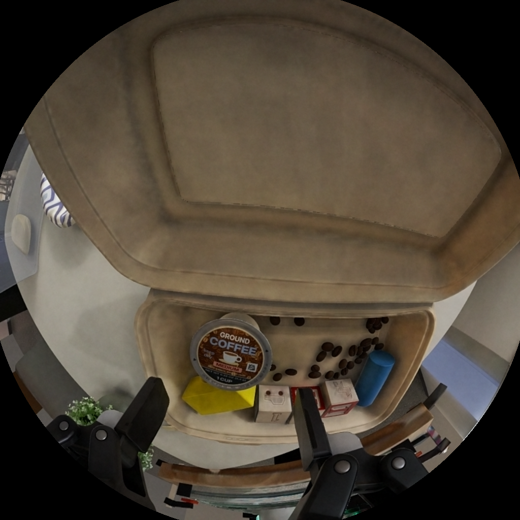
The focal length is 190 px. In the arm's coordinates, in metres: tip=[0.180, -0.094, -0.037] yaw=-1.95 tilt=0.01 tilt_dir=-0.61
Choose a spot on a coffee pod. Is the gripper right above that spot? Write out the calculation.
Coffee pod: pixel (219, 342)
Spot straight below the gripper: (232, 369)
Gap right in the image ≈ -0.007 m
Gap up in the image ≈ 0.017 m
Image right, in the arm's axes = (cos(yaw), sin(yaw)) = (cos(-1.95), sin(-1.95)) = (-0.370, -0.929)
Image up, in the arm's axes = (-sin(yaw), cos(yaw)) = (0.929, -0.370)
Move = gap right * image right + gap up * image up = -0.007 * (-0.370, -0.929) + 0.017 * (0.929, -0.370) = (0.018, 0.000) m
New position = tip + move = (0.180, -0.094) + (0.018, 0.000) = (0.198, -0.094) m
Distance to move = sqrt(0.018^2 + 0.000^2) = 0.018 m
Lined up (within 0.02 m)? 0.018 < 0.02, so yes
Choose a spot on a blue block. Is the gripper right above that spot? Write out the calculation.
Blue block: pixel (374, 379)
Spot straight below the gripper: (232, 369)
Gap right in the image ≈ 0.124 m
Gap up in the image ≈ -0.054 m
Image right, in the arm's axes = (cos(yaw), sin(yaw)) = (cos(-1.95), sin(-1.95)) = (-0.370, -0.929)
Image up, in the arm's axes = (-sin(yaw), cos(yaw)) = (0.929, -0.370)
Move = gap right * image right + gap up * image up = 0.124 * (-0.370, -0.929) + (-0.054) * (0.929, -0.370) = (-0.096, -0.095) m
New position = tip + move = (0.180, -0.094) + (-0.096, -0.095) = (0.084, -0.189) m
Distance to move = sqrt((-0.096)^2 + (-0.095)^2) = 0.135 m
Lined up (within 0.02 m)? 0.135 >= 0.02, so no
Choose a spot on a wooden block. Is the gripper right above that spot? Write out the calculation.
Wooden block: pixel (268, 407)
Spot straight below the gripper: (232, 369)
Gap right in the image ≈ 0.023 m
Gap up in the image ≈ -0.066 m
Image right, in the arm's axes = (cos(yaw), sin(yaw)) = (cos(-1.95), sin(-1.95)) = (-0.370, -0.929)
Image up, in the arm's axes = (-sin(yaw), cos(yaw)) = (0.929, -0.370)
Move = gap right * image right + gap up * image up = 0.023 * (-0.370, -0.929) + (-0.066) * (0.929, -0.370) = (-0.070, 0.003) m
New position = tip + move = (0.180, -0.094) + (-0.070, 0.003) = (0.110, -0.091) m
Distance to move = sqrt((-0.070)^2 + 0.003^2) = 0.070 m
Lined up (within 0.02 m)? 0.070 >= 0.02, so no
